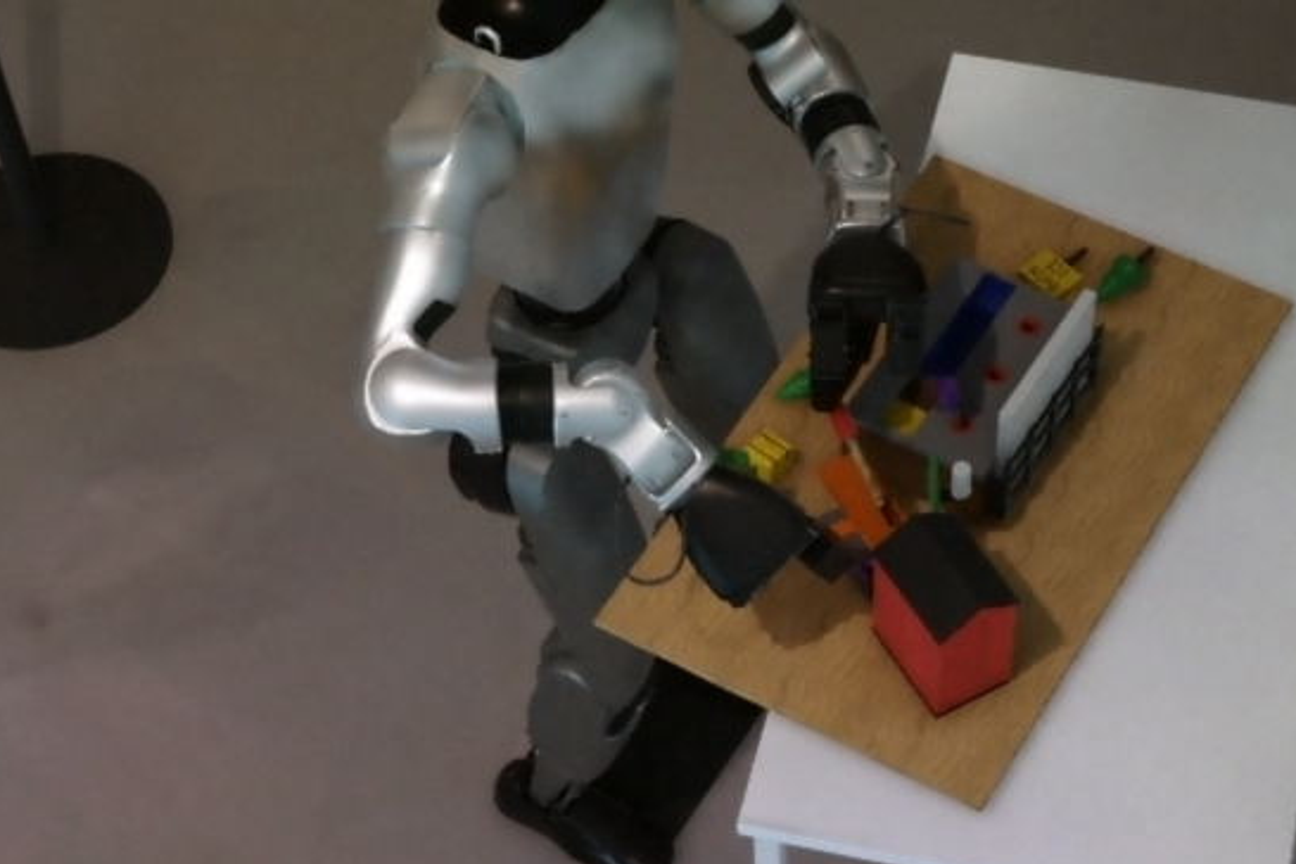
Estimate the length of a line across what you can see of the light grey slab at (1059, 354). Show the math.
True size ≈ 14.8 cm
Edges: (997, 452), (1096, 296)
Size in pixels = √((1096 − 997)² + (452 − 296)²) = 185 px
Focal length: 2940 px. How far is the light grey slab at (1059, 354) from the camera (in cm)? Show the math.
Depth = focal length × true size ÷ size in pixels = 2940 × 14.8 ÷ 185 = 235.2 cm
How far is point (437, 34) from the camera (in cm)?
214.0
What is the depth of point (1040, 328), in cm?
232.3
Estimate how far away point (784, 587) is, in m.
2.27
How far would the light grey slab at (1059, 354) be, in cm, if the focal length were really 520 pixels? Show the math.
Depth = focal length × true size ÷ size in pixels = 520 × 14.8 ÷ 185 = 41.6 cm
